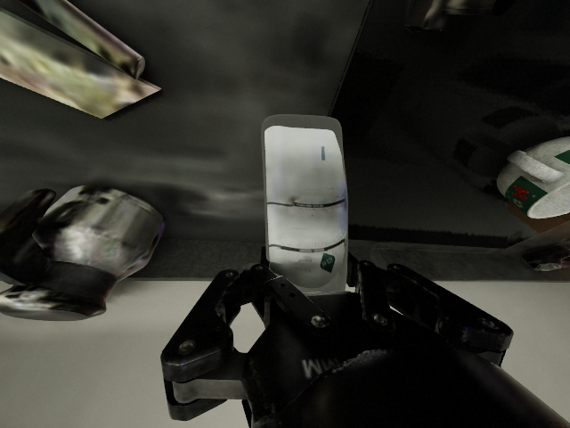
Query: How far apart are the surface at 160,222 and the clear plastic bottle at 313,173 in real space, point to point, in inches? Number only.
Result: 14.5
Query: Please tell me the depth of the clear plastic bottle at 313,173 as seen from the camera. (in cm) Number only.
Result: 13.3
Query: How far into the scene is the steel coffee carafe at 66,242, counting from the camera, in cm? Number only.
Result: 24.5
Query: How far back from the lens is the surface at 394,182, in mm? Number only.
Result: 337
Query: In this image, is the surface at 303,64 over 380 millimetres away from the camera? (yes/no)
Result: No.
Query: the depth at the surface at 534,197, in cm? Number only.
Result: 27.0
